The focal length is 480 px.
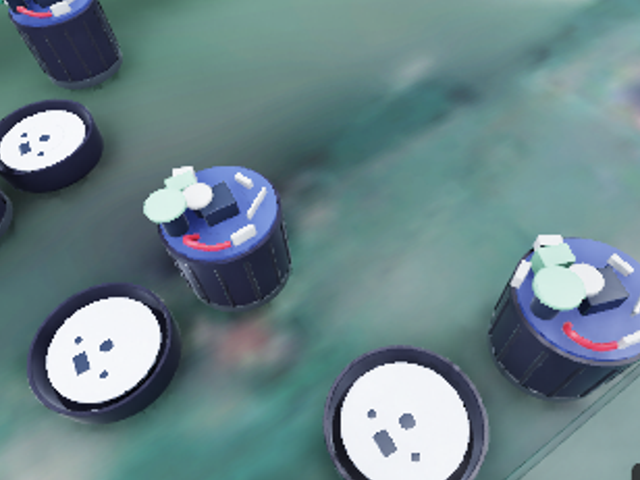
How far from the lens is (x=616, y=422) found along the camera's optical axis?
0.20 meters

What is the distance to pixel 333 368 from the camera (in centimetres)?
22.4

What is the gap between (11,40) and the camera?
409 mm

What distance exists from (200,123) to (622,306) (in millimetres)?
271

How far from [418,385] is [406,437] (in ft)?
0.07

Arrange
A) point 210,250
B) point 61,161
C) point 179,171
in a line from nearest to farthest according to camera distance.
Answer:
1. point 210,250
2. point 179,171
3. point 61,161

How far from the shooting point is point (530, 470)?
0.624 ft

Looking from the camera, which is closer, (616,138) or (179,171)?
(179,171)

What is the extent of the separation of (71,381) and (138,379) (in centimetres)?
3.0

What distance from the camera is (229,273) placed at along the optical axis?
0.21 metres

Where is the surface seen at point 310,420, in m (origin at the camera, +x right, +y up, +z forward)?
(-0.004, -0.083, 0.210)

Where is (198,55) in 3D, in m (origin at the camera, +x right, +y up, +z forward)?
(-0.093, 0.139, 0.380)

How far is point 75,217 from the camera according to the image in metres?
0.29

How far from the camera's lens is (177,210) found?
197mm

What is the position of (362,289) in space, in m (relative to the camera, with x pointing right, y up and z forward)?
(0.022, -0.027, 0.248)

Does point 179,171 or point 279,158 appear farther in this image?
point 279,158

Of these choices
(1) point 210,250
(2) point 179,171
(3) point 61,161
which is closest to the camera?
(1) point 210,250

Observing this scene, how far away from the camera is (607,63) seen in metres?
0.34

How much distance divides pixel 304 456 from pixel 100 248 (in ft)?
0.55

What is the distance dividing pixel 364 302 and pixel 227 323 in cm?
7.1

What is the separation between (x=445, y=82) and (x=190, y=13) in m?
0.22

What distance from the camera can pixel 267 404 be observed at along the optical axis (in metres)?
0.22
